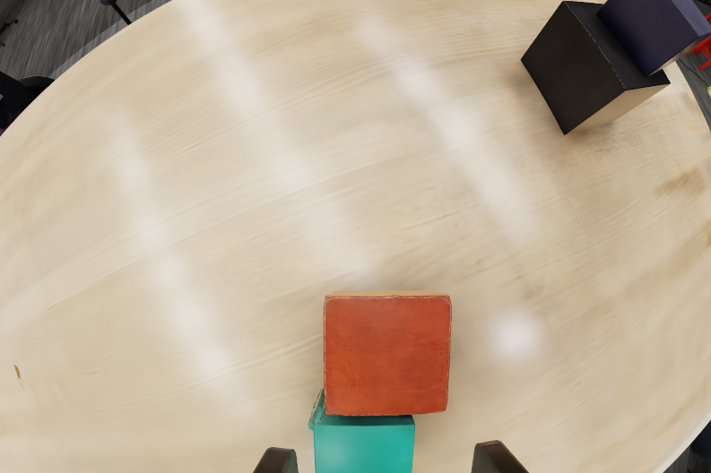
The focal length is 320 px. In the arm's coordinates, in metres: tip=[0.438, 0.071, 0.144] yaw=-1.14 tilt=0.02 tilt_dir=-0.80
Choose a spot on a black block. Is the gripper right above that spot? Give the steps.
Black block: at (580, 95)
Spot straight below the gripper: (376, 407)
Offset right in the image ≈ 0.129 m
Offset up in the image ≈ 0.161 m
Image right, in the arm's axes = (cos(yaw), sin(yaw)) = (cos(-1.14), sin(-1.14)) = (0.418, -0.909)
Image up, in the arm's axes = (-sin(yaw), cos(yaw)) = (0.909, 0.418)
Move = offset right · image right + offset up · image up = 0.129 · (0.418, -0.909) + 0.161 · (0.909, 0.418) = (0.200, -0.050) m
Target = tip + move = (0.438, 0.071) + (0.200, -0.050) = (0.638, 0.021) m
Distance to move = √(0.200² + (-0.050)²) = 0.206 m
Lined up (within 0.02 m)? 0.206 ≥ 0.02, so no
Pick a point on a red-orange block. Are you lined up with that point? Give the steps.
Red-orange block: at (375, 352)
Spot straight below the gripper: (376, 407)
Offset right in the image ≈ 0.000 m
Offset up in the image ≈ 0.023 m
Image right, in the arm's axes = (cos(yaw), sin(yaw)) = (cos(-1.14), sin(-1.14)) = (0.418, -0.909)
Image up, in the arm's axes = (-sin(yaw), cos(yaw)) = (0.909, 0.418)
Move = offset right · image right + offset up · image up = 0.000 · (0.418, -0.909) + 0.023 · (0.909, 0.418) = (0.021, 0.010) m
Target = tip + move = (0.438, 0.071) + (0.021, 0.010) = (0.459, 0.081) m
Distance to move = √(0.021² + 0.010²) = 0.023 m
Lined up (within 0.02 m)? 0.023 ≥ 0.02, so no
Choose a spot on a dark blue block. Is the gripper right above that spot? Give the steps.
Dark blue block: at (629, 12)
Spot straight below the gripper: (376, 407)
Offset right in the image ≈ 0.143 m
Offset up in the image ≈ 0.193 m
Image right, in the arm's axes = (cos(yaw), sin(yaw)) = (cos(-1.14), sin(-1.14)) = (0.418, -0.909)
Image up, in the arm's axes = (-sin(yaw), cos(yaw)) = (0.909, 0.418)
Move = offset right · image right + offset up · image up = 0.143 · (0.418, -0.909) + 0.193 · (0.909, 0.418) = (0.235, -0.049) m
Target = tip + move = (0.438, 0.071) + (0.235, -0.049) = (0.673, 0.022) m
Distance to move = √(0.235² + (-0.049)²) = 0.240 m
Lined up (within 0.02 m)? 0.240 ≥ 0.02, so no
